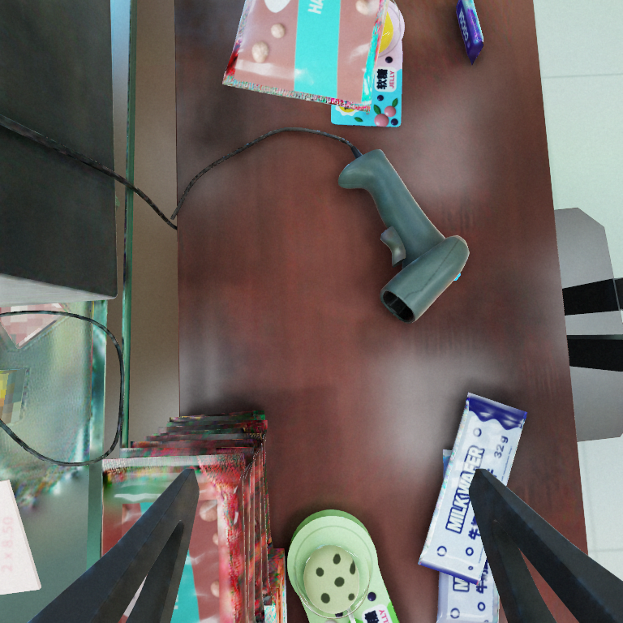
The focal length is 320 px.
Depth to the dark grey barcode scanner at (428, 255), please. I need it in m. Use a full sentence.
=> The camera is separated from the dark grey barcode scanner at (428, 255) by 0.277 m.
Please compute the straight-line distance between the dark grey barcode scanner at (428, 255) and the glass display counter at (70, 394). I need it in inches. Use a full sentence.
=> The segment joining the dark grey barcode scanner at (428, 255) and the glass display counter at (70, 394) has a length of 11.6 in.
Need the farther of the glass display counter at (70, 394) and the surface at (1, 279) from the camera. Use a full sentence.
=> Comparing how far the glass display counter at (70, 394) and the surface at (1, 279) are from the camera, the farther is the glass display counter at (70, 394).
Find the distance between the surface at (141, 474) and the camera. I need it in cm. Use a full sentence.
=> The camera is separated from the surface at (141, 474) by 20.0 cm.
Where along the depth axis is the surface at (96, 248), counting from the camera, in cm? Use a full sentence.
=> The surface at (96, 248) sits 20.6 cm from the camera.
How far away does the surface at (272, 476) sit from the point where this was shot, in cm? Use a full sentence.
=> Relative to the camera, the surface at (272, 476) sits at a depth of 31.9 cm.
